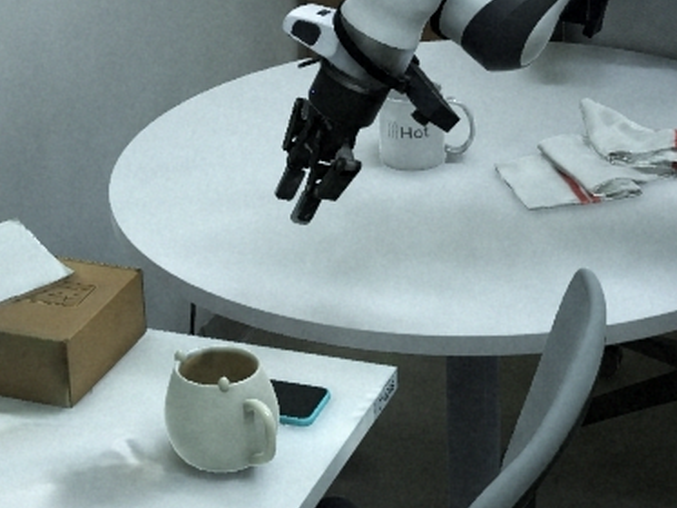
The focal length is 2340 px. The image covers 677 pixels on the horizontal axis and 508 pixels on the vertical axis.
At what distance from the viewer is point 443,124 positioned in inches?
94.66

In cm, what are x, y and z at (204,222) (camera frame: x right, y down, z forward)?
(-16.2, -3.8, 282.2)

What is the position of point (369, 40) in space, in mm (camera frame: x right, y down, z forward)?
(31, -213, 2339)

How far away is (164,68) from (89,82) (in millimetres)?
261

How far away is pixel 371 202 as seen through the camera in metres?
2.86

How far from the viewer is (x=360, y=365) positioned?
8.157 ft

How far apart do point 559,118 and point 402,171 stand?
26.0cm

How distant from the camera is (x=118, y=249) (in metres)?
3.63

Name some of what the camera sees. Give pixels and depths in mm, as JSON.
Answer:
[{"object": "cream mug", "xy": [202, 430], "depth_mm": 2252}, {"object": "white towel", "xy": [592, 166], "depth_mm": 2874}]

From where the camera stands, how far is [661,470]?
12.129ft

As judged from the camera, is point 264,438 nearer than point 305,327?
Yes

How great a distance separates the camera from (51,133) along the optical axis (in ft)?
11.06

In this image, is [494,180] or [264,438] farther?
[494,180]

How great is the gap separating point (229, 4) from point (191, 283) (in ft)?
4.34

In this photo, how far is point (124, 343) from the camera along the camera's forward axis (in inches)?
99.07

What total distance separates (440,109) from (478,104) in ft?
2.44

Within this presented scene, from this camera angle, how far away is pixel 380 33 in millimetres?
2335

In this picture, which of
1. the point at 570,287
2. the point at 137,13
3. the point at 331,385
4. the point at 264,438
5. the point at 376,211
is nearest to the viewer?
the point at 570,287
